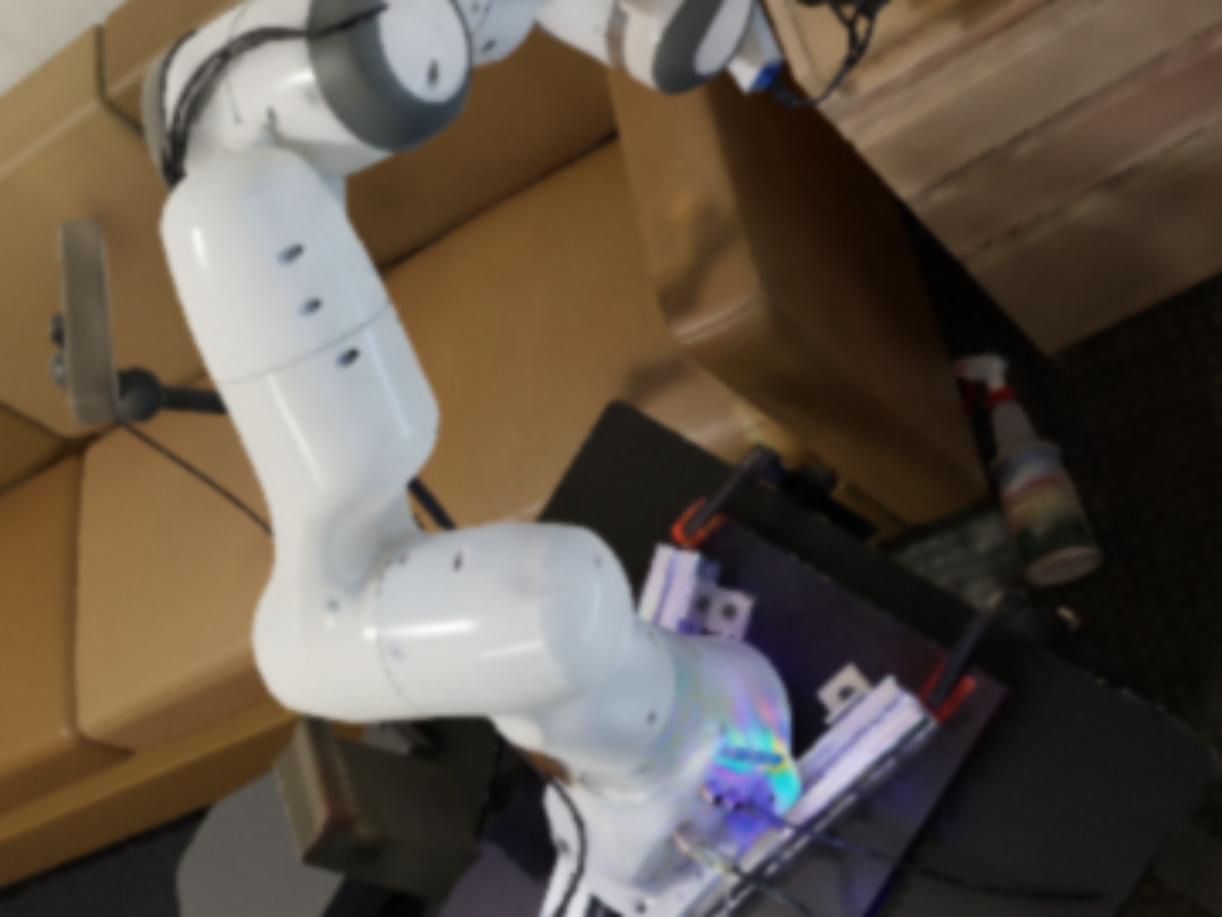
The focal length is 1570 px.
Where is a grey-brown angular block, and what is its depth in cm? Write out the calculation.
Pixel: (405, 820)
Edge pixels: (278, 776), (481, 857)
Size in the image = sqrt((481 - 278)^2 + (857 - 776)^2) = 219 px
Real size: about 17.7 cm
Depth = focal length * real size / size in the image = 1570 * 17.7 / 219 = 126.9 cm
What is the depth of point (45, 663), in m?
2.340
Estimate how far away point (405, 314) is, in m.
2.109
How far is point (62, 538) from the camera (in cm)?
243.7
